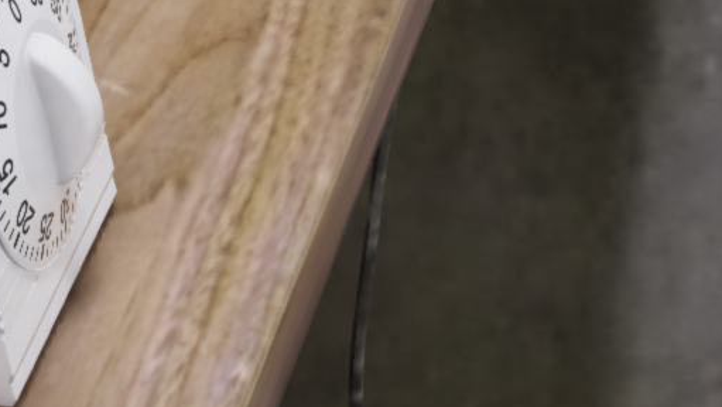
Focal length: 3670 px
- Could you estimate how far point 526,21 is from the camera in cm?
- Approximately 168 centimeters.
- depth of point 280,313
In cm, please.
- Approximately 77 centimeters.
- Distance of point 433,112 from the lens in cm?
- Approximately 171 centimeters.
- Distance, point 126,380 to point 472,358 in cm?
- Approximately 104 centimeters.
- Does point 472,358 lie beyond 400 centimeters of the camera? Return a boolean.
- False
